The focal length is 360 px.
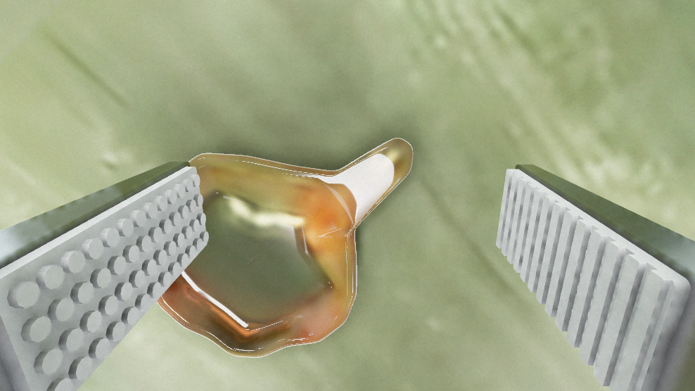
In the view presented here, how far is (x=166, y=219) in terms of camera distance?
80 millimetres

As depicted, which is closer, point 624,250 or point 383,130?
point 624,250

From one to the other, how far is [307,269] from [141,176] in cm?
7.2

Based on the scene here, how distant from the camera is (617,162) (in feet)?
0.471

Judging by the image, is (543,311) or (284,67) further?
(543,311)

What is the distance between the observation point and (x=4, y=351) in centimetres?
4.7

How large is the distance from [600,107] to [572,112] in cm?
1.2

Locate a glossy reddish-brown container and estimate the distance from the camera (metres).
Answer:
[266, 285], 0.141 metres

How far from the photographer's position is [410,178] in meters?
0.145

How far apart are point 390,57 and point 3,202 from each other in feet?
0.509

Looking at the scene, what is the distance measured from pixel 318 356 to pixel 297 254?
0.055 m

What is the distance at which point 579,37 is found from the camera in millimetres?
134

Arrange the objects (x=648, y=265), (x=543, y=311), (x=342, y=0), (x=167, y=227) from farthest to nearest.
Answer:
(x=543, y=311)
(x=342, y=0)
(x=167, y=227)
(x=648, y=265)

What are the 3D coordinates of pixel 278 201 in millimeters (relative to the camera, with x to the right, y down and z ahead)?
(-24, 2, 132)

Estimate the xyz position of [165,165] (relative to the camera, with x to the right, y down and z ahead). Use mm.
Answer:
(-43, -7, 91)

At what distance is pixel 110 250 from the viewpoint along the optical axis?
6.4 cm

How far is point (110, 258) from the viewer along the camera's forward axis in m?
0.064

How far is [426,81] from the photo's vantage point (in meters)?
0.137
